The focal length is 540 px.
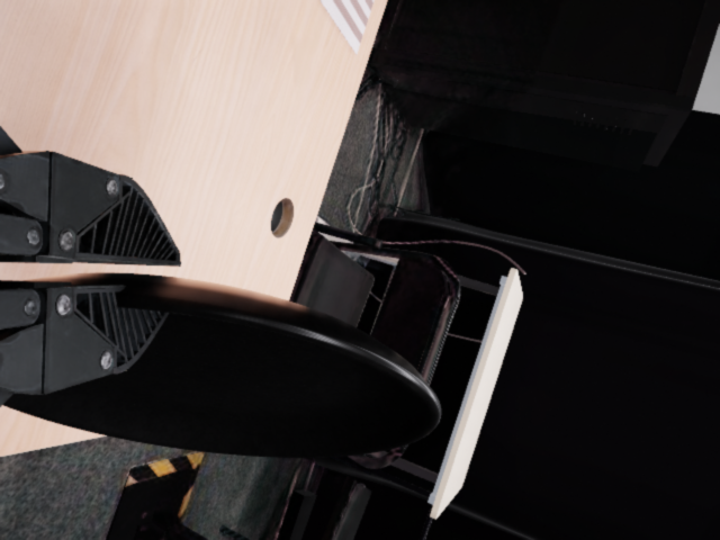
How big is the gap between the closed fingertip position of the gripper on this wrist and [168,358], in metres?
0.06

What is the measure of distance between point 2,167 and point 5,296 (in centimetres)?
2.6

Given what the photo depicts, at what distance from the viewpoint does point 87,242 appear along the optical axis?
0.455 ft

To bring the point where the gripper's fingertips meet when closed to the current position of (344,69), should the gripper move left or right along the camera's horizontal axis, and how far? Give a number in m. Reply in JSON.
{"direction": "right", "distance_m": 0.056}

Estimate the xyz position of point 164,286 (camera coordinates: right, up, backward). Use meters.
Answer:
(-0.057, -0.005, -0.158)

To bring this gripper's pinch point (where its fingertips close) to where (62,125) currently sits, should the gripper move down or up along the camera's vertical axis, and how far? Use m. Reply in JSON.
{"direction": "up", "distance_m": 0.105}

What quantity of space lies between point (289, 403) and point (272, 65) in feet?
1.29

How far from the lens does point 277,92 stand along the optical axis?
0.58 m

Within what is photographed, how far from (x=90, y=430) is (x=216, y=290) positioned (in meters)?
0.19

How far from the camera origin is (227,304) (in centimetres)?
15.6

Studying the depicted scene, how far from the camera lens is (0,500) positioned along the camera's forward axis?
1096 mm

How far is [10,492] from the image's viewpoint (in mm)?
1113

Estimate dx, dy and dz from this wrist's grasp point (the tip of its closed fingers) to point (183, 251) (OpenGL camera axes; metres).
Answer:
(-0.092, 0.025, -0.326)

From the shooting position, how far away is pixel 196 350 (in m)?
0.23

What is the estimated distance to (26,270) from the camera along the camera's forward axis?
14.80 inches

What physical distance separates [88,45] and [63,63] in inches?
0.91

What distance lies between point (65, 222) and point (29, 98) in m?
0.28

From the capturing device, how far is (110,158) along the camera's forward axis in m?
0.41

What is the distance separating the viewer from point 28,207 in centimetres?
11.6

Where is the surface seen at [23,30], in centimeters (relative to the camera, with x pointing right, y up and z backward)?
(-20.4, 14.4, -32.9)

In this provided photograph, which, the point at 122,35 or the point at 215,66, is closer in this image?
the point at 122,35

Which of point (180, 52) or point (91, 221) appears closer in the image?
point (91, 221)

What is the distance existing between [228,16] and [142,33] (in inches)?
4.01

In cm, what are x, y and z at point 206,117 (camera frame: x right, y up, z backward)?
(-13.9, 13.8, -49.4)

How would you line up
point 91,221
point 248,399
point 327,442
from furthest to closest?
point 327,442, point 248,399, point 91,221

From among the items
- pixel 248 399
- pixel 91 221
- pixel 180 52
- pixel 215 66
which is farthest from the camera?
pixel 215 66
